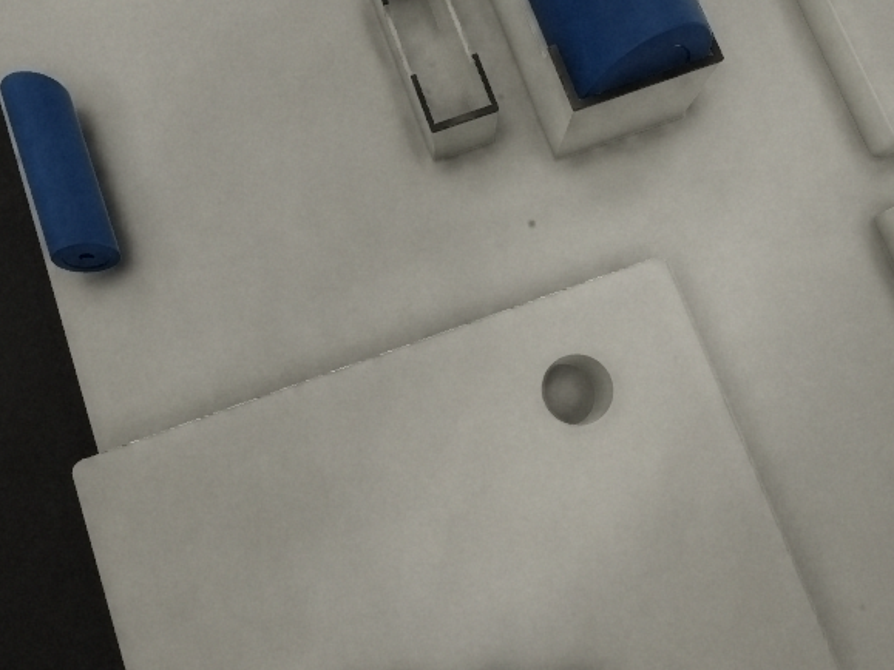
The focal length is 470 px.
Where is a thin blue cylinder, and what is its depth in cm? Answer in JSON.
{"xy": [73, 210], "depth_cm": 11.6}
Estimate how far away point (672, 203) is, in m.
0.13
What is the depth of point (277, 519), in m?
0.11
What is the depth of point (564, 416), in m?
0.12
